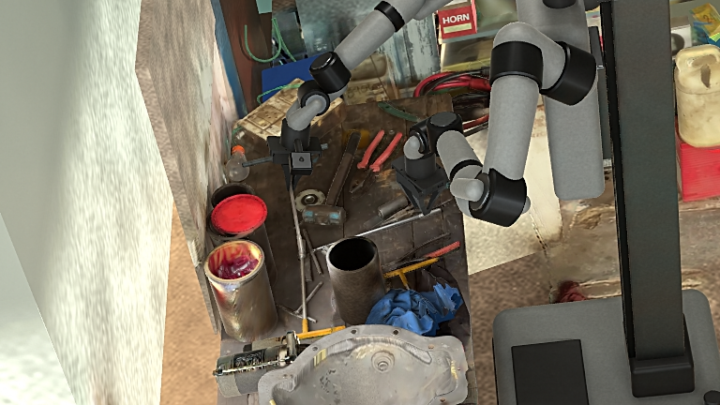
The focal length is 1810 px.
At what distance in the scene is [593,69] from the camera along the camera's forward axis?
3.028 metres

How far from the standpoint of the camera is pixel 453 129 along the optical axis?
315.3cm

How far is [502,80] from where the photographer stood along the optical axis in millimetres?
2953

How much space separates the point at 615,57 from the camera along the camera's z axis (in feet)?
10.397

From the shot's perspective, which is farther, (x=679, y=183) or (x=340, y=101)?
(x=679, y=183)

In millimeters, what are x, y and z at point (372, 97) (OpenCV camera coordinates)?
(29, -238, 4123)

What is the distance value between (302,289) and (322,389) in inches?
12.45

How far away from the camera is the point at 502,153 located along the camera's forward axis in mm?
2916

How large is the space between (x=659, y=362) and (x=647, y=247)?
32.3 centimetres

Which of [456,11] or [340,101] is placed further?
[456,11]

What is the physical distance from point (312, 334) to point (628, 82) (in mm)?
735

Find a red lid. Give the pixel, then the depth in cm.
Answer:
[236,213], 337.1 cm

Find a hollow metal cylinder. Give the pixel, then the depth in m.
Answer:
(345,261), 3.347 m

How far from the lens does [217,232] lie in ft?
11.195

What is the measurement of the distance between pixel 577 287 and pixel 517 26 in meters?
1.366

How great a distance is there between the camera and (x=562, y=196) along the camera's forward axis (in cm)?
334.6

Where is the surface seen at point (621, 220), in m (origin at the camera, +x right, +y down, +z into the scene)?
(0.497, 0.035, 3.446)

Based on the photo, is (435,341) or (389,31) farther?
(389,31)

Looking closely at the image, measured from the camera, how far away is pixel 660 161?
3.332 m
